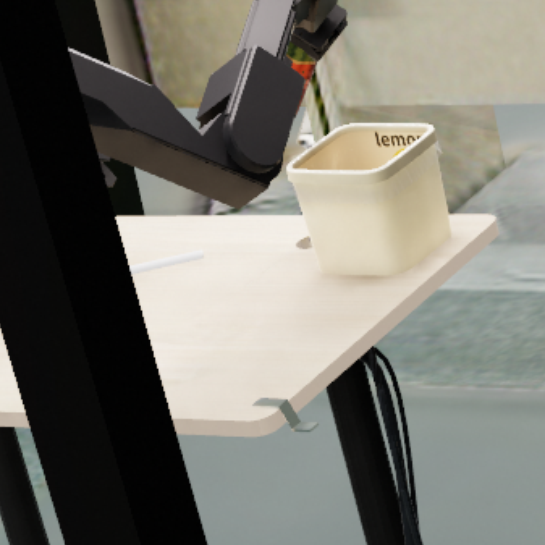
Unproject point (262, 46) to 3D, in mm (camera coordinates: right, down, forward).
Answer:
(-12, -274, 3950)

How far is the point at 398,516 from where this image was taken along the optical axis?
166.28 inches

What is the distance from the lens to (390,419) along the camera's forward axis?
4119 millimetres

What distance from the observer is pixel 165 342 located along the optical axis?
418.1 centimetres

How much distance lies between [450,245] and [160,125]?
606 mm

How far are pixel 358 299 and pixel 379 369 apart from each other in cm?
9.3

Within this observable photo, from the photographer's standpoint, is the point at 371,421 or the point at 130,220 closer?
the point at 371,421

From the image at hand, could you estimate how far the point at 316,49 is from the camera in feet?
13.614

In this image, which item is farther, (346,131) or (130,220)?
(130,220)

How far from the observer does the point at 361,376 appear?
4.150 metres

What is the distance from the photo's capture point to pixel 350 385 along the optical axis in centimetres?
414.4

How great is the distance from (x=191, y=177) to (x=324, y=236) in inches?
17.18

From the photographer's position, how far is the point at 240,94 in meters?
3.856

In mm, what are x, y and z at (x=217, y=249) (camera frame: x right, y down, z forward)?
(-75, -31, 4450)

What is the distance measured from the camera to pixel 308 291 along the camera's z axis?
13.851ft

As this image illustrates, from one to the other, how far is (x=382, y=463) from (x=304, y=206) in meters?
0.349

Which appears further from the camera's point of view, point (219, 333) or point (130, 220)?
point (130, 220)
